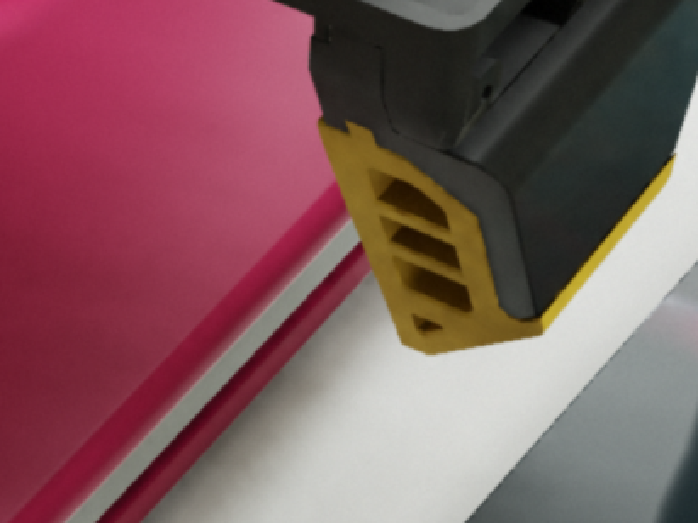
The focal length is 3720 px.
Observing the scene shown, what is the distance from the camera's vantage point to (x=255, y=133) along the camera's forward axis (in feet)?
1.744

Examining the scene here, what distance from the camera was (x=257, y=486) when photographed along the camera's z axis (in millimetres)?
518

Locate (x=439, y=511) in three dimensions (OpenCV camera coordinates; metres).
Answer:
(0.012, 0.035, 0.516)

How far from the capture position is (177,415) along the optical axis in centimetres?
50.7

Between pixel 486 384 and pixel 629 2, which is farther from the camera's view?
pixel 486 384

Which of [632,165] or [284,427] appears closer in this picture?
[632,165]

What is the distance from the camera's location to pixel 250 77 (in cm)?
54.0

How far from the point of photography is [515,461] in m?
0.524

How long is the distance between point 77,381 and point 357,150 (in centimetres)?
7.1

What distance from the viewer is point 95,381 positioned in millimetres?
493

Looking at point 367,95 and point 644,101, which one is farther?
point 644,101

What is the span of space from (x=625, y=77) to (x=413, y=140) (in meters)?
0.033

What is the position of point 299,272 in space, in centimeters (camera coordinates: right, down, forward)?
(-0.7, 0.2, 51.9)

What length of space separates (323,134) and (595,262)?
0.147 ft

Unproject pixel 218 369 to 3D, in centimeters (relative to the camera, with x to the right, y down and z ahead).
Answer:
(-1.8, 1.5, 51.3)

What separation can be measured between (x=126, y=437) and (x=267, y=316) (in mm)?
39

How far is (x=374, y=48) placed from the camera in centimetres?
41.8

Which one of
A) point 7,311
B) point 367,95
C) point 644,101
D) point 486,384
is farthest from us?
point 486,384

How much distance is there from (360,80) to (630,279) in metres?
0.137

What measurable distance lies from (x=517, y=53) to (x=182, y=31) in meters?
0.120

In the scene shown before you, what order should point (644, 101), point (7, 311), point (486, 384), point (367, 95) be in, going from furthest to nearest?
point (486, 384), point (7, 311), point (644, 101), point (367, 95)

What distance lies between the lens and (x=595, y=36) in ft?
1.452

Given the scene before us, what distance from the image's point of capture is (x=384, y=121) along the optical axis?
0.428 meters
